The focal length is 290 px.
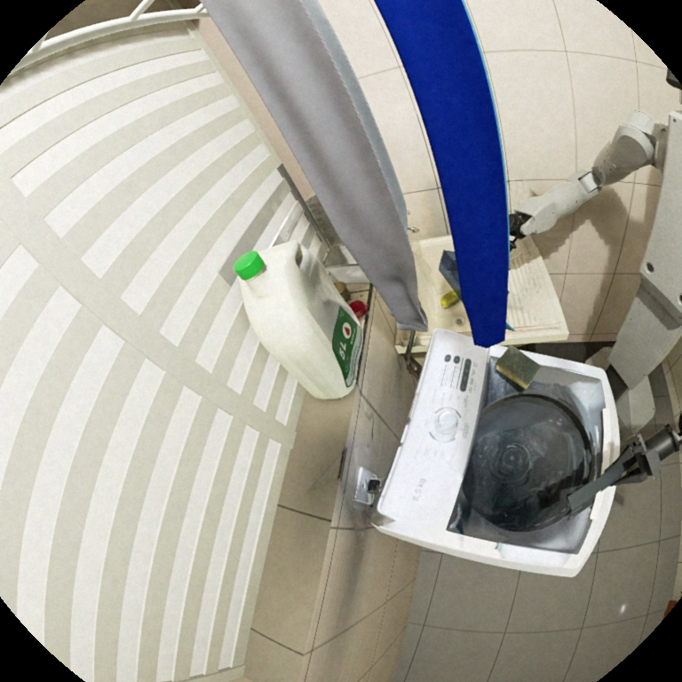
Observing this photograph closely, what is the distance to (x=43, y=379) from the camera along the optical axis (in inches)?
8.05

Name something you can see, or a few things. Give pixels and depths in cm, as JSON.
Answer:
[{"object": "blue hanging cloth", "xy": [440, 90], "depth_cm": 16.6}, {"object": "grey hanging cloth", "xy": [347, 188], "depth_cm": 34.8}, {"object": "white washing machine", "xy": [412, 503], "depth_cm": 59.2}, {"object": "scrub sponge", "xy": [511, 365], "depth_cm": 69.1}, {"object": "white detergent jug", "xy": [323, 356], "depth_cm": 54.2}]

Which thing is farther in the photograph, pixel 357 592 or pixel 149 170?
pixel 357 592

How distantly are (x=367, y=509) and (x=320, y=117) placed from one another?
78.1 centimetres

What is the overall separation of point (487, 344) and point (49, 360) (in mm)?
605

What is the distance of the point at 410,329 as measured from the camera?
2.180 feet

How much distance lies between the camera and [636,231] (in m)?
0.815

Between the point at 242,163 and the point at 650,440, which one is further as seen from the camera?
the point at 242,163

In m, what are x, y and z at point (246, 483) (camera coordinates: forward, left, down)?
(0.483, 0.176, 0.265)

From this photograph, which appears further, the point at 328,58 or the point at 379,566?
the point at 379,566

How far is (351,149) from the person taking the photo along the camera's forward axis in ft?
0.987

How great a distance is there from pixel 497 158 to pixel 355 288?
0.662 meters

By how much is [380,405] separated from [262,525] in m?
0.445

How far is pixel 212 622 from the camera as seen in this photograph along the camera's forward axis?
31.7 centimetres

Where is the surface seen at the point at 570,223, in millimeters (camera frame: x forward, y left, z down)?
(969, -1039, -532)

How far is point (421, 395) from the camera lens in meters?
0.728

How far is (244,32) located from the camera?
184 mm

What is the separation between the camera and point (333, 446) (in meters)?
0.587
